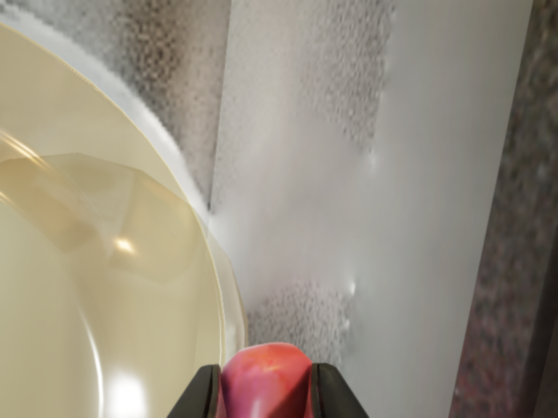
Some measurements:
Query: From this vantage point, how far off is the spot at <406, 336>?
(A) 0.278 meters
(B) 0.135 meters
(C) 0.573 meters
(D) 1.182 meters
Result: (B)
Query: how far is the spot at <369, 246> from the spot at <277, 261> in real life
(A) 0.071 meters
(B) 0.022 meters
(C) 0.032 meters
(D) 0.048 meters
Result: (D)
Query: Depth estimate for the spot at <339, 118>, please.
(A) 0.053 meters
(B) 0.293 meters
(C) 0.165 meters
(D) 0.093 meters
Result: (C)
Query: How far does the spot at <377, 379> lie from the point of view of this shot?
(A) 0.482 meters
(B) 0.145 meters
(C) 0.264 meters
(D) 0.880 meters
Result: (B)
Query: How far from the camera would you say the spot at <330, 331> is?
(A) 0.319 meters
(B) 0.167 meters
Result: (B)
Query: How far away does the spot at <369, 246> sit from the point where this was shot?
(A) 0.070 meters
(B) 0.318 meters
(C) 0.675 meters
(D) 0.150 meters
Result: (D)
